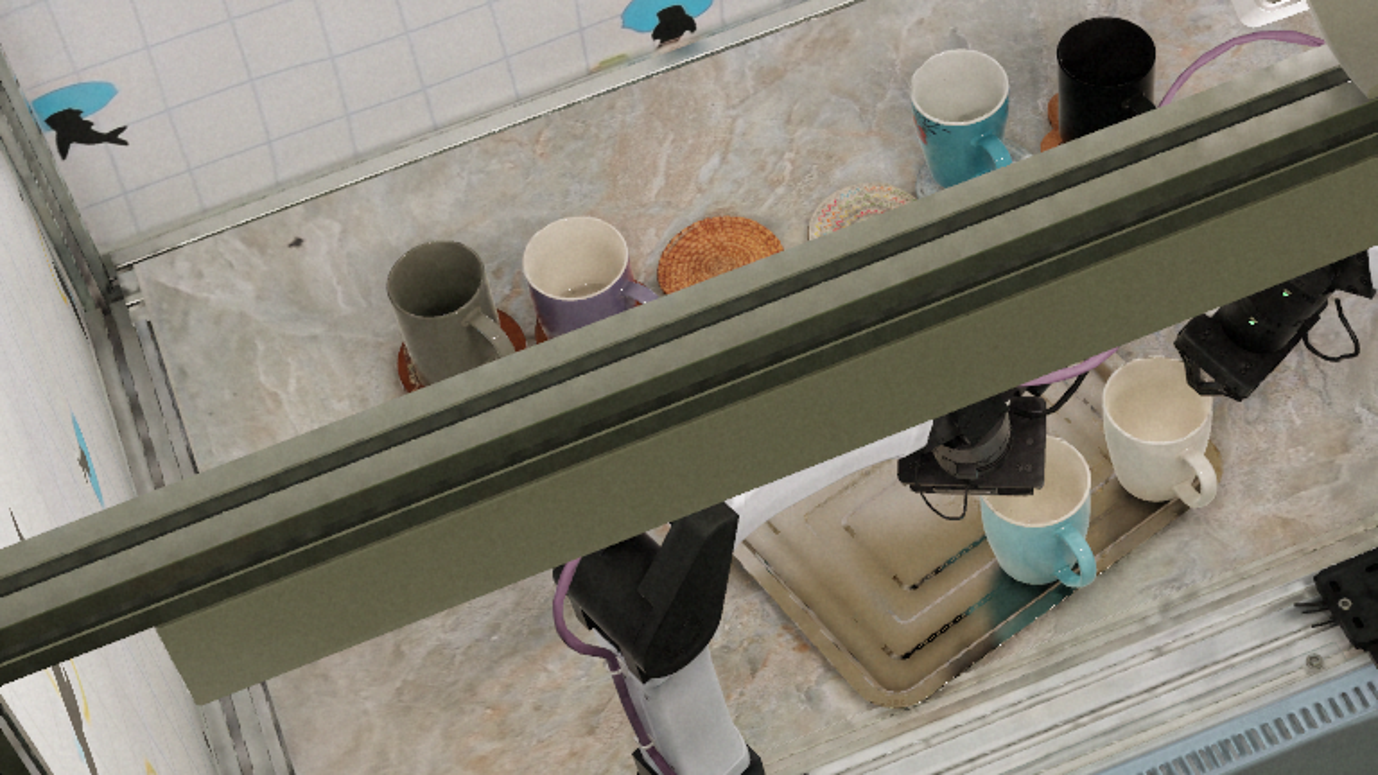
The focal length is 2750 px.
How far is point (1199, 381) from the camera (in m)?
2.044
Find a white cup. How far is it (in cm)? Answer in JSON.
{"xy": [1165, 460], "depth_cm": 205.9}
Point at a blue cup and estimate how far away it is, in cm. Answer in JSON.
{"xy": [948, 137], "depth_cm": 225.4}
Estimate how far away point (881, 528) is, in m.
2.149
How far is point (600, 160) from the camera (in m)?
2.412
